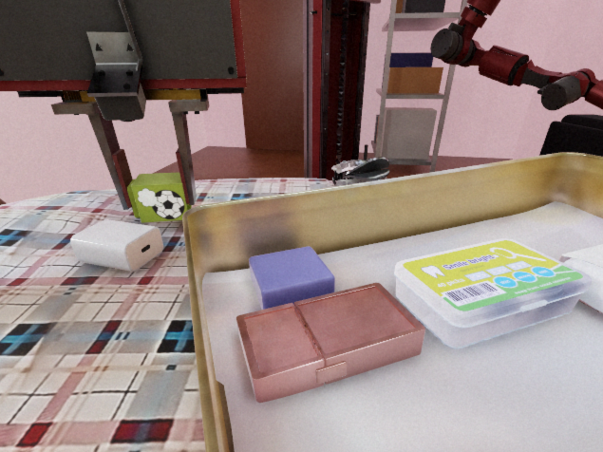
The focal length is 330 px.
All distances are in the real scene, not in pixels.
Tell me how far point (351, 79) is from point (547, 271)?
878 millimetres

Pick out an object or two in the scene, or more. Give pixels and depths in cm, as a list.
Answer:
- green toy brick [156, 206]: 28.2 cm
- copper coloured flat box [322, 353]: 12.4 cm
- clear floss pick box [491, 287]: 14.9 cm
- white phone charger [145, 243]: 24.2 cm

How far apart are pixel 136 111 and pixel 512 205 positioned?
280 mm

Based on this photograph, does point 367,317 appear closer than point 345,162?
Yes

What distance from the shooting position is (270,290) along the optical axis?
160 millimetres

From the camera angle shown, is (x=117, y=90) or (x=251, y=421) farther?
(x=117, y=90)

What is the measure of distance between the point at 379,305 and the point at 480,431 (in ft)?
0.210

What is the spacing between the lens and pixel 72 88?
0.777ft

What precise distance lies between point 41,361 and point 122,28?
20.0 cm

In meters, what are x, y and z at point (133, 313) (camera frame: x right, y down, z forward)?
(-0.098, 0.054, 0.189)

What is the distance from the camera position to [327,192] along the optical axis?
0.208 metres

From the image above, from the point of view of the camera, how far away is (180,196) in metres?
0.283

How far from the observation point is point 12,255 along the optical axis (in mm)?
251

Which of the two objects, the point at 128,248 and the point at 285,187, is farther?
the point at 285,187

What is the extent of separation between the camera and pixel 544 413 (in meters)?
0.109

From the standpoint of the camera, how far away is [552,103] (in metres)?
0.828

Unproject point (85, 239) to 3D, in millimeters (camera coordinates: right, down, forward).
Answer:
(-148, 14, 233)

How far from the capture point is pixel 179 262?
24.7cm
